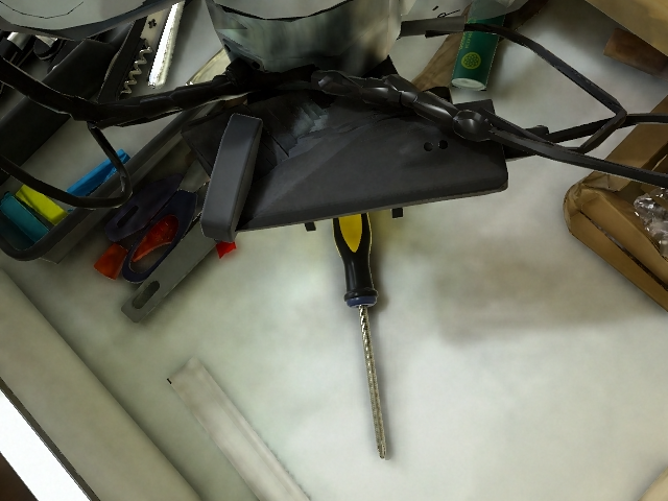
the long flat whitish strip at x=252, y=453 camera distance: 498 millimeters.
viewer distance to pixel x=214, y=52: 586 millimeters.
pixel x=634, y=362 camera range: 486 millimeters.
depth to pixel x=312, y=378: 513 millimeters.
